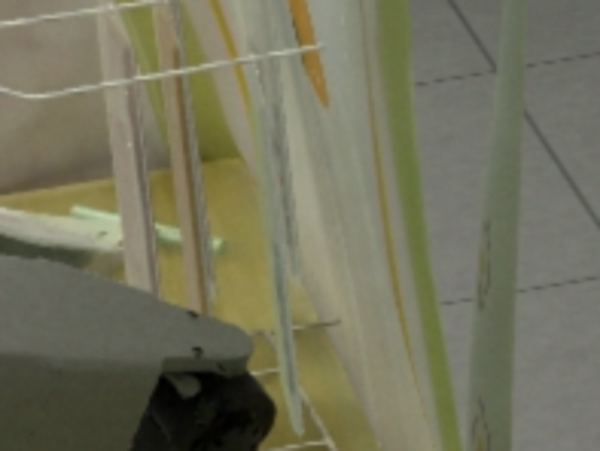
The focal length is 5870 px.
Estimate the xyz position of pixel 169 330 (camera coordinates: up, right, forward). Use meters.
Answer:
(-0.057, -0.071, 3.204)

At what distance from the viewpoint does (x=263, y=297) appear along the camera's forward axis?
12.851 ft

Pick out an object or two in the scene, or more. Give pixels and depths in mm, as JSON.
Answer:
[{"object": "pink ruler set packet", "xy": [147, 257], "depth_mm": 3653}, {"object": "orange ruler set packet", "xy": [187, 220], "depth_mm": 3672}]

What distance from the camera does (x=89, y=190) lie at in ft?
13.544

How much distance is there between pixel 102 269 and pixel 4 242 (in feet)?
0.258

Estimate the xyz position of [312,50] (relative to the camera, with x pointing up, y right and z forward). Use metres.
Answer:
(0.105, 0.007, 3.526)

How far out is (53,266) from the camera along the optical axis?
126.47 inches

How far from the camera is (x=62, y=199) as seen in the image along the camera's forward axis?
13.509 feet

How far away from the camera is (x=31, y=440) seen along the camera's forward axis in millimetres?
3187

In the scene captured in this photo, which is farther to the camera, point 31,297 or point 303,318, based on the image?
point 303,318

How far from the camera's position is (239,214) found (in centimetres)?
405.7

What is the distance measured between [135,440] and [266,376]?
54.5 cm

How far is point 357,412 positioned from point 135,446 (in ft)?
1.616

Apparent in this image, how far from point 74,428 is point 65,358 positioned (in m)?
0.049

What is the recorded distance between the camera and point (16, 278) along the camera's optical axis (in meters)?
3.195

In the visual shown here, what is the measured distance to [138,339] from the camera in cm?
319.0

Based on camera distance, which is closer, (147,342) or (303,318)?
(147,342)
